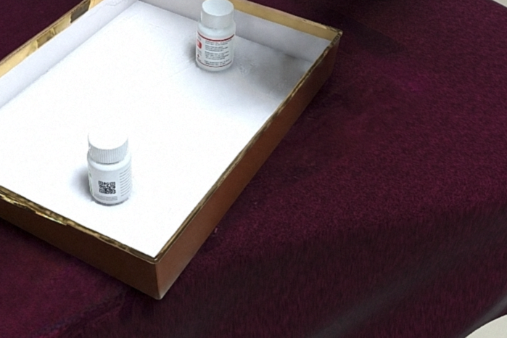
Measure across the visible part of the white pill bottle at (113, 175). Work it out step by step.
Actual size ≈ 3.3 cm
Endpoints: (89, 177), (132, 174)
Size in pixels = √((132 − 89)² + (177 − 174)²) = 43 px
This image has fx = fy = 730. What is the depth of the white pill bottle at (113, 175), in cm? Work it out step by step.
Depth = focal length × actual size / size in pixels = 730 × 3.3 / 43 = 56.0 cm
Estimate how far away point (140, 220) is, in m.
0.55
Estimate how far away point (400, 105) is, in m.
0.67
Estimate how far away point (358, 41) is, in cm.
74.9
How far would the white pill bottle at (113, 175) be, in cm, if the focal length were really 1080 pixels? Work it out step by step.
Depth = focal length × actual size / size in pixels = 1080 × 3.3 / 43 = 82.9 cm
